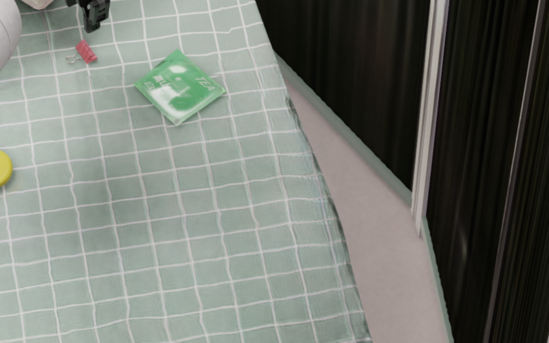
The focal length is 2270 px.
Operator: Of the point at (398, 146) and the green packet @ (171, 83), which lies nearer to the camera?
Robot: green packet @ (171, 83)
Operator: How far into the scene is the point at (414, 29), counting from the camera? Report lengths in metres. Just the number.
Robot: 3.65
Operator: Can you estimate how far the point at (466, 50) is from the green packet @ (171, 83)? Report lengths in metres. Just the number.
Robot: 0.45
